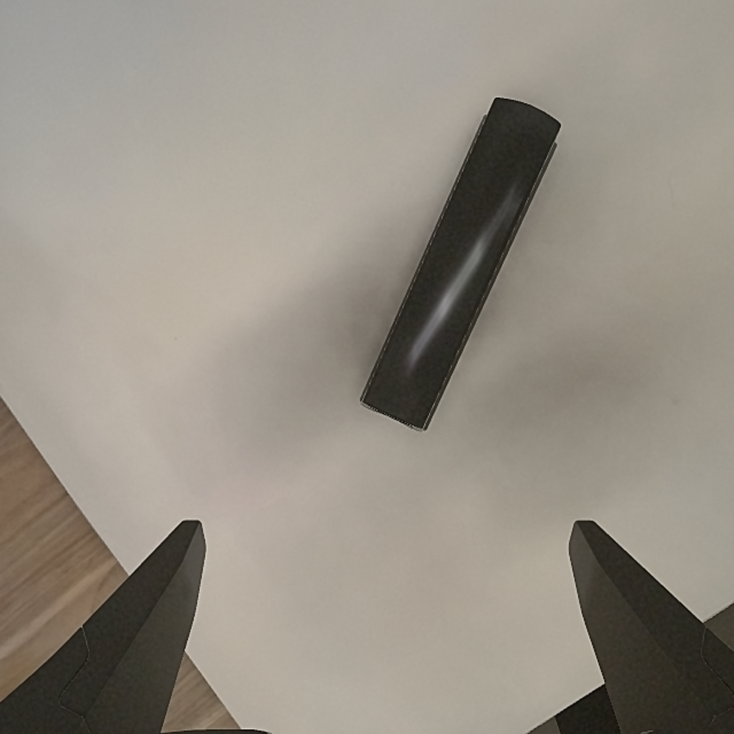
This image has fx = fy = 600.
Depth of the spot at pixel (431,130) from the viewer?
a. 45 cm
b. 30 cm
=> b. 30 cm
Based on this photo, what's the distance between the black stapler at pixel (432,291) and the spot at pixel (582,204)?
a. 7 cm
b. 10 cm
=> b. 10 cm
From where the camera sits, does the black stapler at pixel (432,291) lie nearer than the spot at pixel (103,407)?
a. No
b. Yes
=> b. Yes
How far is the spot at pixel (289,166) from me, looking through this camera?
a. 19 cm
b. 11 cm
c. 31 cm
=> c. 31 cm
